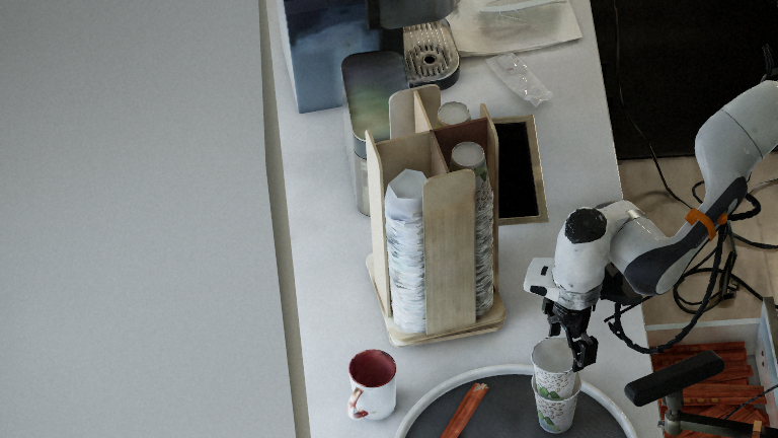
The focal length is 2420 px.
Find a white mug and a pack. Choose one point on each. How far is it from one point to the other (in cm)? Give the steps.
White mug: pixel (366, 382), depth ~ 446.7 cm
Pack: pixel (729, 388), depth ~ 462.6 cm
Offset in the image plane ~ 69.3 cm
Depth offset = 462.6 - 446.7 = 15.9 cm
Distance = sqrt(offset in the image plane**2 + depth offset**2) = sqrt(69.3**2 + 15.9**2) = 71.1 cm
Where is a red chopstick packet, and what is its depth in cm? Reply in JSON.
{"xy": [467, 405], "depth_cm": 442.2}
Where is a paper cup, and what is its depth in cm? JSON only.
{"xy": [552, 421], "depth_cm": 434.3}
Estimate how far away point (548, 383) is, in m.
4.27
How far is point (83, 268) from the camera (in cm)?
268.6
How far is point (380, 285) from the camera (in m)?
4.56
